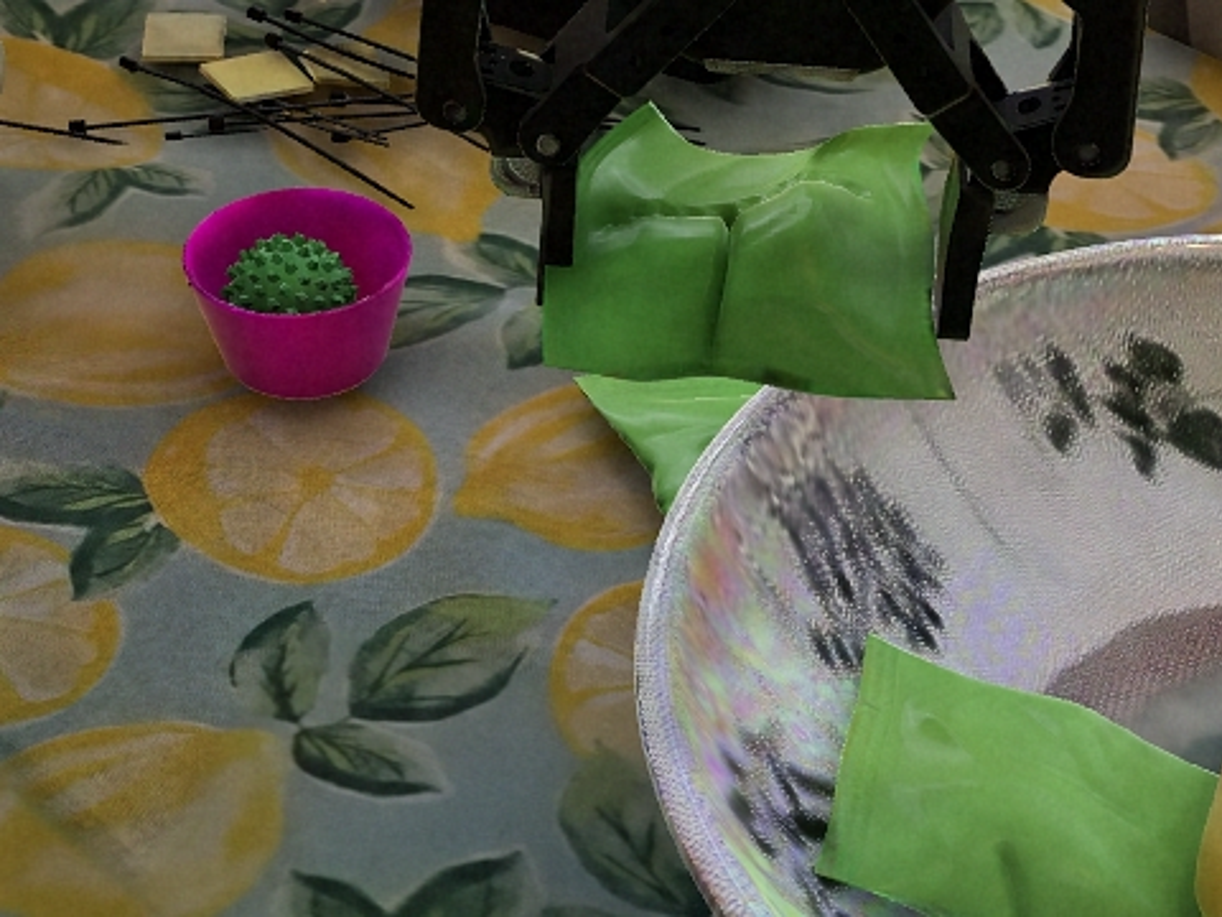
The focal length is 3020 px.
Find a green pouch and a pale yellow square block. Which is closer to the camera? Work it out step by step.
Green pouch: pixel (833, 291), depth: about 63.0 cm
Pale yellow square block: pixel (166, 29), depth: about 92.4 cm
Comparison: 63.0 < 92.4
Closer to the camera: green pouch
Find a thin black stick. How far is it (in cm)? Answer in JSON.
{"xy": [128, 64], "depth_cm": 90.4}
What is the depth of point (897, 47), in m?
0.60
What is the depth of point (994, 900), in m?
0.63
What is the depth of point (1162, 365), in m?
0.76
